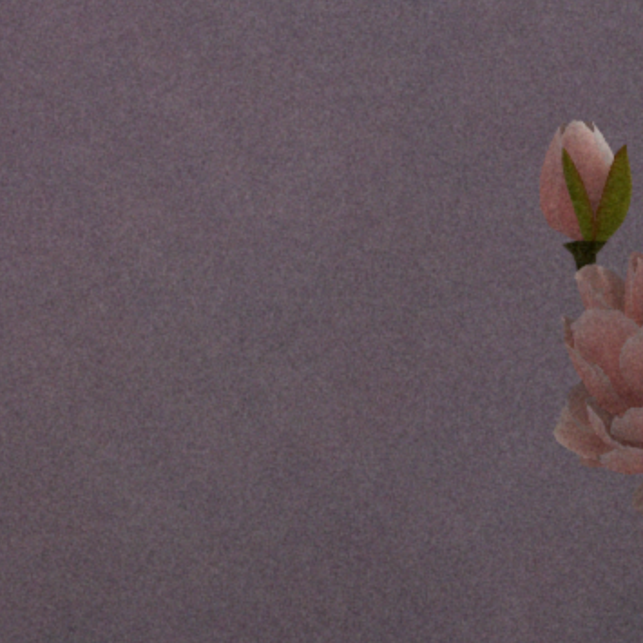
### In this picture, how far from the camera is the spot at pixel 455,162? (in meters)
Around 0.712 m.

### Report the depth value at the spot at pixel 294,580. (in meters)
Around 0.670 m.

### What distance separates the spot at pixel 26,270 from the camera? (in meters)
Around 0.589 m.

### Distance from the spot at pixel 598,308 to the spot at pixel 294,580? (in meters)
Around 0.364 m.

### Let me know the depth of the spot at pixel 598,308. (in meters)
Around 0.332 m.

### Tell me the distance between the camera and the spot at pixel 531,627. (in meters)
Around 0.758 m.

### In this picture, how far from the camera is the spot at pixel 562,270? (in meters)
Around 0.756 m.

### What distance is the spot at pixel 596,569 from the camera at? (in meters)
Around 0.783 m.

